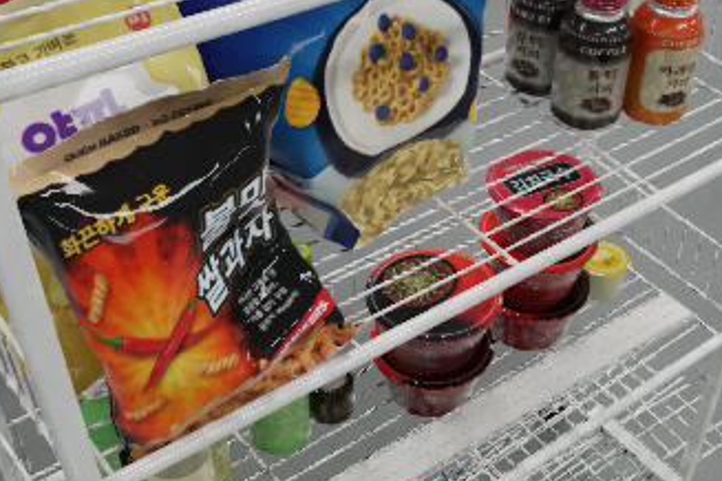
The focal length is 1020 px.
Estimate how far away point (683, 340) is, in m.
1.652
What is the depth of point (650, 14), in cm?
86.8
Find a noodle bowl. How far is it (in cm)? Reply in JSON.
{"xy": [458, 387], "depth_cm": 95.0}
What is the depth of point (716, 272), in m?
1.785
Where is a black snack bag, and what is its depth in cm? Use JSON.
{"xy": [113, 221], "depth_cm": 54.1}
